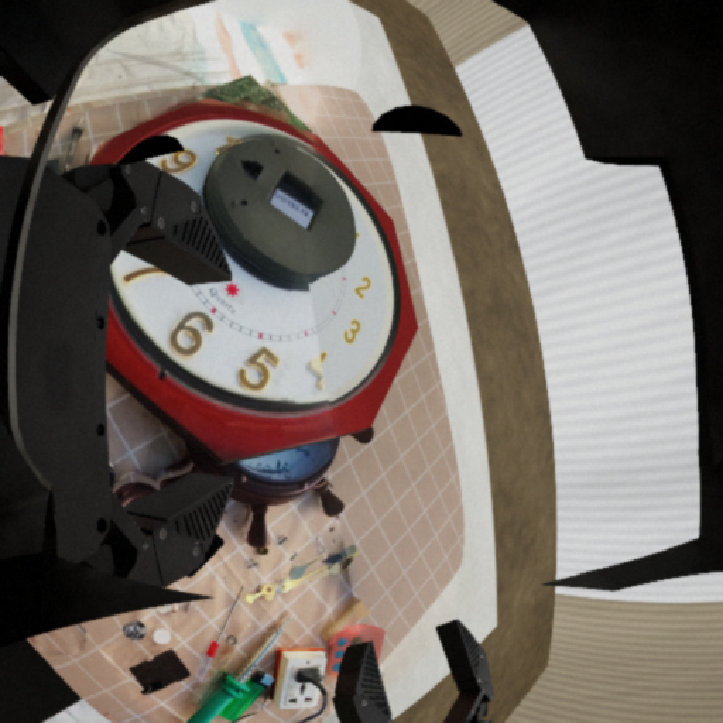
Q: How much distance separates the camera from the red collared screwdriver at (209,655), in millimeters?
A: That's 268 millimeters.
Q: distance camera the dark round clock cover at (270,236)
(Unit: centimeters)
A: It's 34.3 centimeters away.
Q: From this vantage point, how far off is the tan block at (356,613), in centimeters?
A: Roughly 38.0 centimeters.
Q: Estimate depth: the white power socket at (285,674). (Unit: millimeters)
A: I'd estimate 295 millimeters.
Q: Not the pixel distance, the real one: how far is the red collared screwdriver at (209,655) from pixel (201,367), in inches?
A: About 12.2 inches, straight-line.
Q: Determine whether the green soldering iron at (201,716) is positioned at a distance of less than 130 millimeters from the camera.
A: No.
